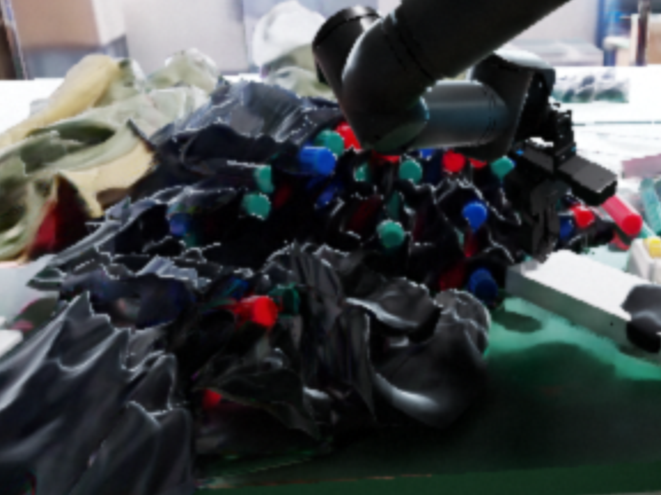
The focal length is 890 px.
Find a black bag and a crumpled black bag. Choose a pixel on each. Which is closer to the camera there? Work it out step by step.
Black bag: at (17, 438), depth: about 87.1 cm
Crumpled black bag: at (395, 317), depth: about 106.7 cm
Compare the depths: 87.1 < 106.7
Answer: black bag
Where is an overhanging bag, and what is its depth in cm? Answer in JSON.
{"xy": [145, 454], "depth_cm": 87.6}
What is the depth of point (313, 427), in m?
0.956
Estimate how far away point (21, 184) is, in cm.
150.1
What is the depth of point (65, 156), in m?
1.545
